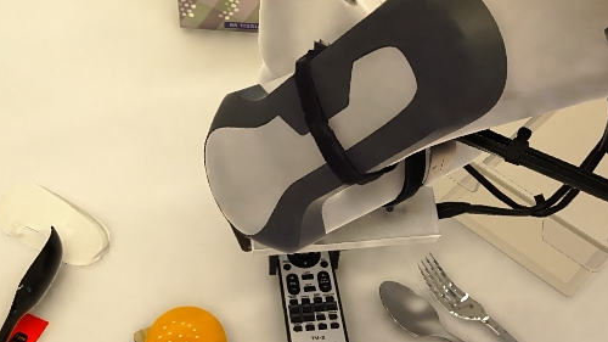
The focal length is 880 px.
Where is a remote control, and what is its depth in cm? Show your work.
Position in the image: (308, 313)
Edge pixels: (283, 312), (341, 304)
Size in the image = √((341 − 283)² + (312 − 304)²) = 59 px
Real size ≈ 5.0 cm
Depth = focal length × real size / size in the image = 880 × 5.0 / 59 = 74.6 cm
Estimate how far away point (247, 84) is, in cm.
99.3
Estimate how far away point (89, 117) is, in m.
0.964
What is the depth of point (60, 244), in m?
0.807
